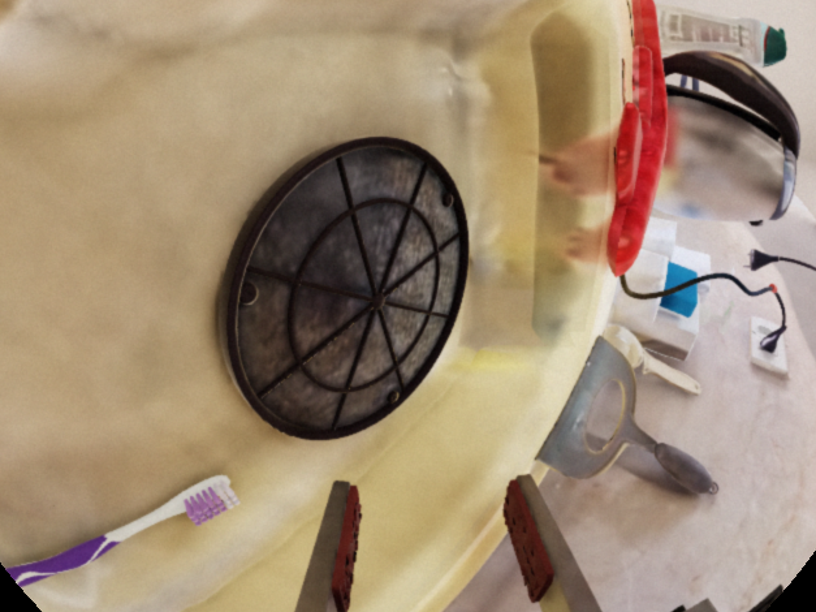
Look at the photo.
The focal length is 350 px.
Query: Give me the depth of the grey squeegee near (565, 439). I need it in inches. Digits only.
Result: 10.0
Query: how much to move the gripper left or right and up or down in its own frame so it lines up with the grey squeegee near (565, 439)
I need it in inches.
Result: right: 5.2, down: 3.8
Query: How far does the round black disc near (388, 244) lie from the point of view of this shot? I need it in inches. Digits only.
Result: 7.2
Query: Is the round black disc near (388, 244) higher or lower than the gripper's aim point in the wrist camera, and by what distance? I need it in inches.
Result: up: 3.0
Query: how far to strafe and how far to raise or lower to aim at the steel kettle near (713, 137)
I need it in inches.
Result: right: 12.0, up: 7.2
